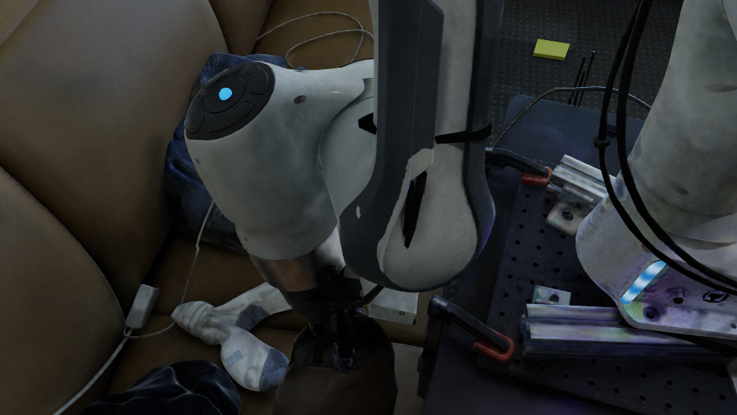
- Who is nearer to the camera, the white socks @ (x=243, y=350) or point (x=24, y=178)? Format: JSON
- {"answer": "point (x=24, y=178)"}
- How far does the yellow block @ (x=554, y=49) sit from the cord @ (x=584, y=88)? Use centimeters. Format: JSON
- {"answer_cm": 133.2}
- Camera distance of point (x=41, y=10)? Use centimeters. Format: JSON
- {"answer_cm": 87.3}
- Between the white charger @ (x=132, y=320) and the white socks @ (x=243, y=350), what's the distance? Use centimeters. Format: JSON
- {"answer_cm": 20.6}
- Measure how far point (x=296, y=371) and point (x=319, y=108) are from each other. Use centimeters. Format: JSON
- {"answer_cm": 37.3}
- Between the white charger @ (x=132, y=320) and the yellow block @ (x=554, y=49), which is nearer the lens? Format: JSON
- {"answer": "white charger"}
- Tell which is farther away: point (x=319, y=108) or the cord @ (x=584, y=88). Format: JSON
- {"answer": "cord @ (x=584, y=88)"}
